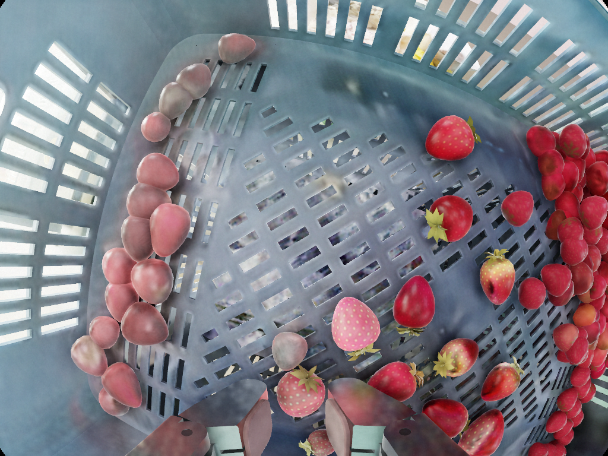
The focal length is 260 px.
the red strawberry seen at <493, 385> z-depth (cm):
14
distance to point <60, 289> minus distance to point <548, 325> (cm):
28
the dusky pink strawberry seen at <152, 327> distance from lens (cm):
14
point <541, 217> depth value (cm):
32
